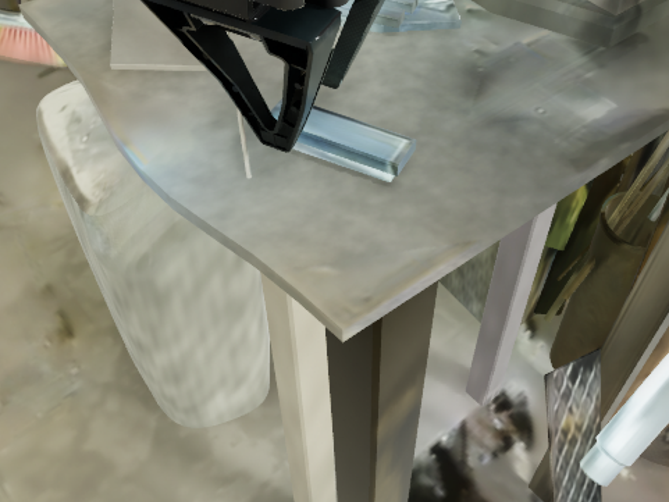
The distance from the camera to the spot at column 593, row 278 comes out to 109.0 cm.
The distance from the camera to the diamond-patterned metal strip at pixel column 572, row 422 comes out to 86.7 cm.
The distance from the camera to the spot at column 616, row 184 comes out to 111.8 cm.
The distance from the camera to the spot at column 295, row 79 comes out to 27.2 cm.
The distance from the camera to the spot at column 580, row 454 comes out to 88.8 cm.
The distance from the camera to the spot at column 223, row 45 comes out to 27.7 cm.
